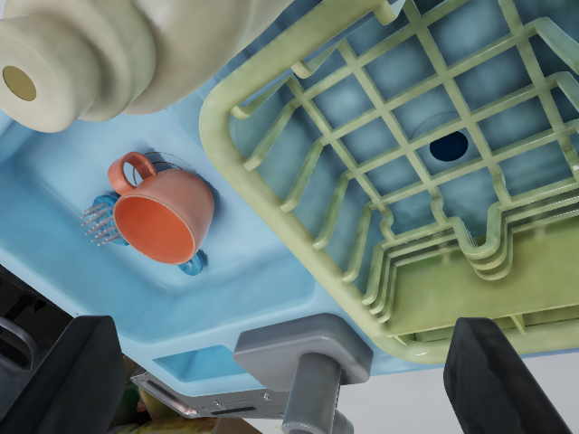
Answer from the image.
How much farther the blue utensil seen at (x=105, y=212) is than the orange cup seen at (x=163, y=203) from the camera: 6 cm.
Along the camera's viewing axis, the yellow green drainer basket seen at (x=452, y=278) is 21 cm out.
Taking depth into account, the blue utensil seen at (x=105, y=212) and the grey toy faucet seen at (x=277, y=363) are 17 cm apart.
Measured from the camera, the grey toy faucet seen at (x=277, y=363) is 24 cm away.
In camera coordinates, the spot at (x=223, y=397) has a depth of 54 cm.
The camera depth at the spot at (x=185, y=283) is 35 cm.
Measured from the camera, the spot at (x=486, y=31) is 16 cm away.
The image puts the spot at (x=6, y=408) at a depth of 136 cm.
